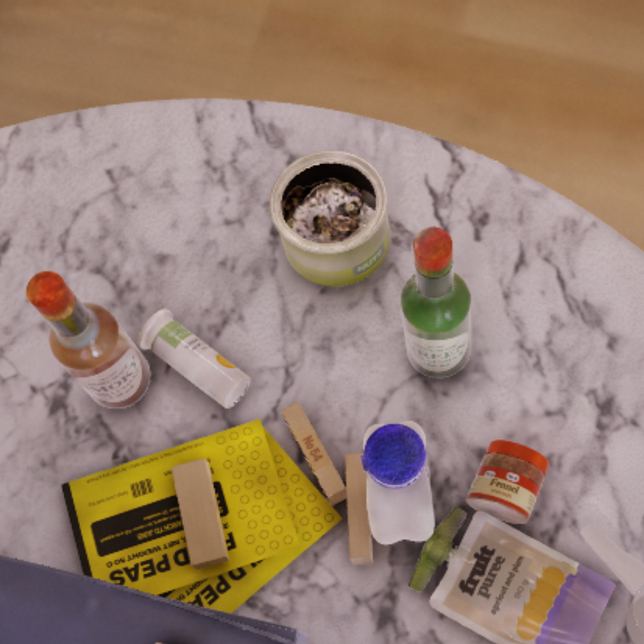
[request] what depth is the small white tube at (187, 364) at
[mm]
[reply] Its depth is about 914 mm.
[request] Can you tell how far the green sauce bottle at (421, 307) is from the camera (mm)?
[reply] It's about 826 mm away.
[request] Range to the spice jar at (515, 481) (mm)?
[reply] Around 836 mm.
